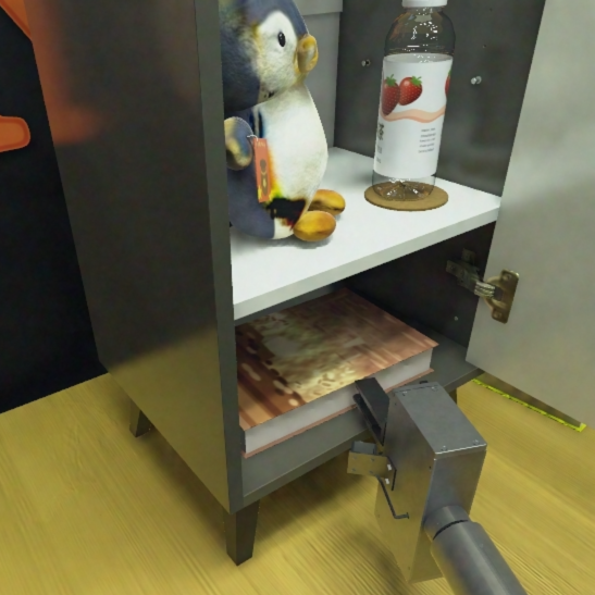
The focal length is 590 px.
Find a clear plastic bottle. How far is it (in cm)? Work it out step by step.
Pixel: (414, 36)
Edges: (380, 95), (445, 103)
Apparent size = √((445 - 380)² + (103 - 95)²) = 65 px
Real size ≈ 6.3 cm
Distance = focal length · real size / apparent size = 590 · 6.3 / 65 = 57.2 cm
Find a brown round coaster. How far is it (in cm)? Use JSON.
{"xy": [417, 205], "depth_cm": 61.6}
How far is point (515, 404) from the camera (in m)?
0.859
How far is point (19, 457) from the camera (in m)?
0.801
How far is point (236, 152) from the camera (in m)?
0.455
